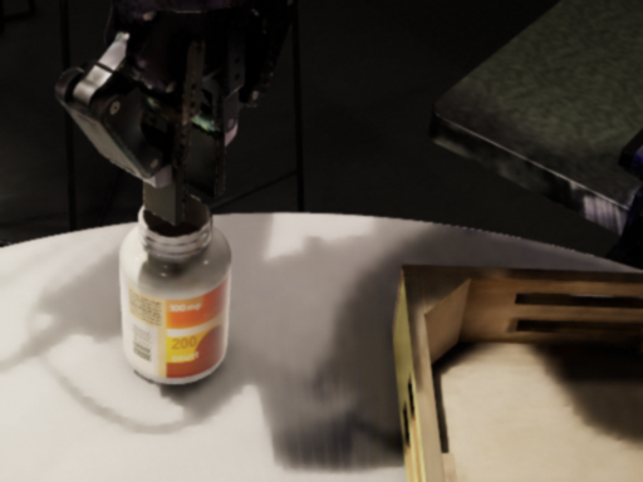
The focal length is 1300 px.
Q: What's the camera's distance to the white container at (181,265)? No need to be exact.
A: 25in.
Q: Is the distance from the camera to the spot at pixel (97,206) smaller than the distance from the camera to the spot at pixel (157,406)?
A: No.
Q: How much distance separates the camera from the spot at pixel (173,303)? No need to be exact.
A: 25in.
